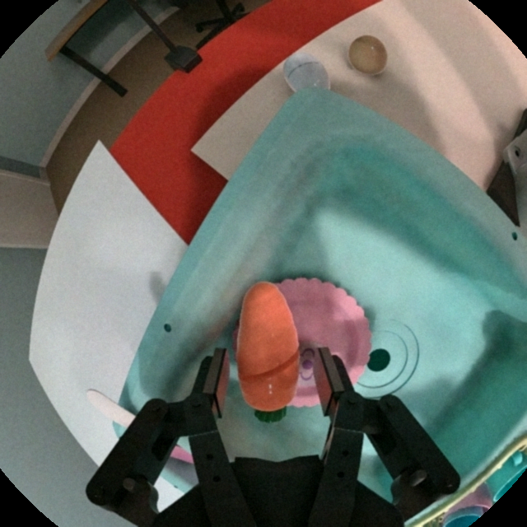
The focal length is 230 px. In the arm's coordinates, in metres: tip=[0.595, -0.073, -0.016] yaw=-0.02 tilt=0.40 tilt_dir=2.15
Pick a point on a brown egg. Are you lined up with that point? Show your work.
Brown egg: at (367, 62)
Where the gripper would land: (277, 351)
Gap right in the image ≈ 0.089 m
Gap up in the image ≈ 0.258 m
Image right, in the arm's axes = (cos(yaw), sin(yaw)) = (cos(-0.02), sin(-0.02)) = (1.000, -0.020)
Image up, in the arm's axes = (-sin(yaw), cos(yaw)) = (0.020, 1.000)
Move = gap right · image right + gap up · image up = 0.089 · (1.000, -0.020) + 0.258 · (0.020, 1.000) = (0.094, 0.256) m
Target = tip + move = (0.595, -0.073) + (0.094, 0.256) = (0.689, 0.183) m
Length of the move = √(0.094² + 0.256²) = 0.273 m
Lined up (within 0.02 m)? 0.273 ≥ 0.02, so no
